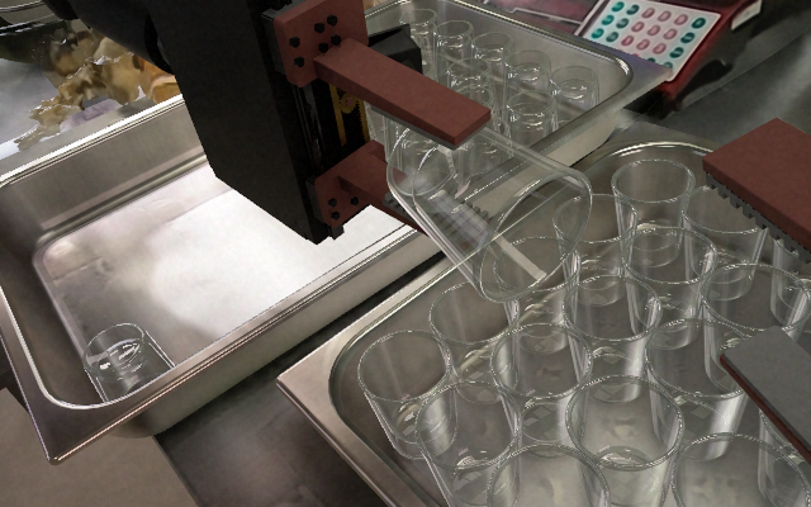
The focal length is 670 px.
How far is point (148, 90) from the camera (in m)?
0.843
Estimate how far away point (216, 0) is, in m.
0.250
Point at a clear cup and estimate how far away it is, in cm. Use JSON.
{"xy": [489, 184], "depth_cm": 20.7}
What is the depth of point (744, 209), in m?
0.141
